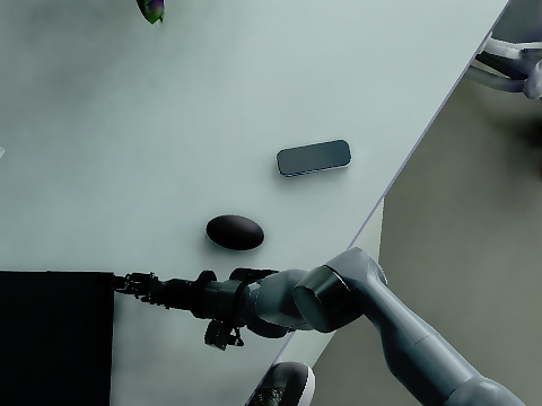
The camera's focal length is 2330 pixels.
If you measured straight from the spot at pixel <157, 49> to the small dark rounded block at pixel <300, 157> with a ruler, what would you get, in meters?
0.31 m

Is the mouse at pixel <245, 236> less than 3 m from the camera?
no

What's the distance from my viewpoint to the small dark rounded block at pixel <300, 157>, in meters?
3.89 m

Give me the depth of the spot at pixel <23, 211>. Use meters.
3.89 m

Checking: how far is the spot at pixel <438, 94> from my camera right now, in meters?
3.93 m

